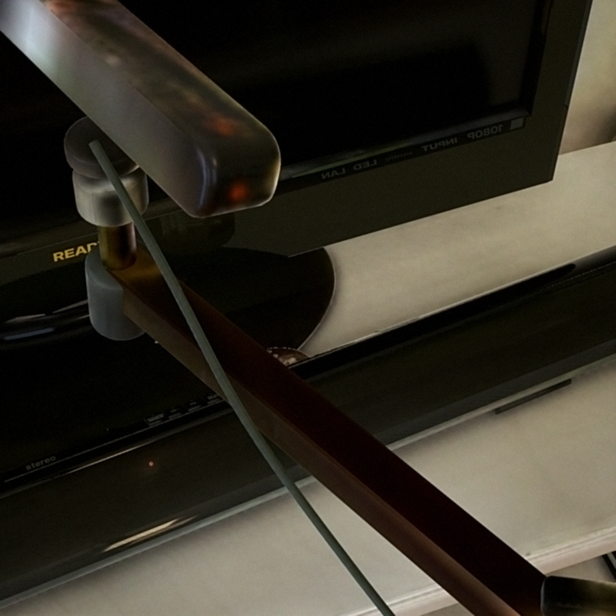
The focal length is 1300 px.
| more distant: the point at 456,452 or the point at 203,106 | The point at 456,452 |
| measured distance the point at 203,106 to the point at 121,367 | 21 in |
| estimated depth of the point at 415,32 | 34 in |
